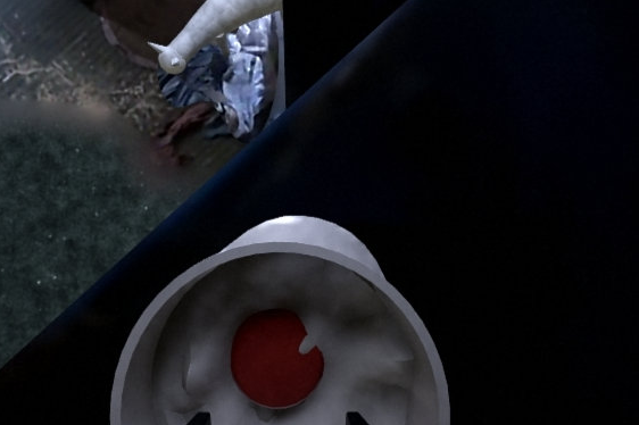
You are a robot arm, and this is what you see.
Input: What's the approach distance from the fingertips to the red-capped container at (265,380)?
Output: About 0.9 inches
